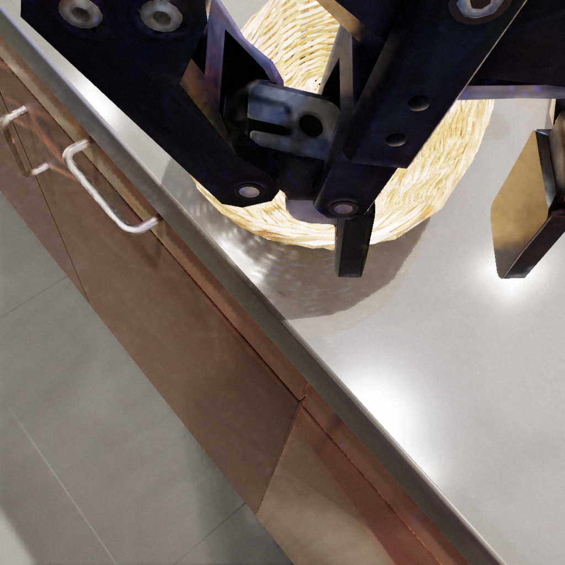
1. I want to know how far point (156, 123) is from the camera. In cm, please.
About 10.0 cm
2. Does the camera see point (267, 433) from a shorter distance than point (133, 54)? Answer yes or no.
No
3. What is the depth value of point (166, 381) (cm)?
About 101.2 cm
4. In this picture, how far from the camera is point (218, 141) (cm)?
About 10.4 cm
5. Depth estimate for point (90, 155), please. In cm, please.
About 56.7 cm
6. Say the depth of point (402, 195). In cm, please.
About 37.5 cm
